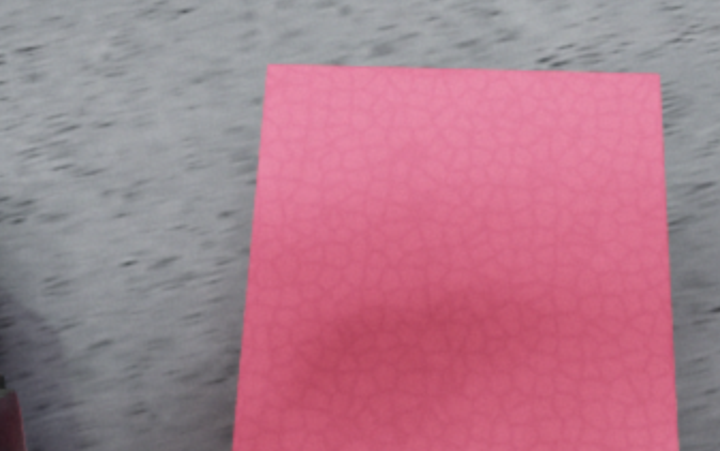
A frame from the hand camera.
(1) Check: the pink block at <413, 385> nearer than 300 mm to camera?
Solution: Yes
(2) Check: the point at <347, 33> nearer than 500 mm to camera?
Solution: Yes
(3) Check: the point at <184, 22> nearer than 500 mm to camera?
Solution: Yes
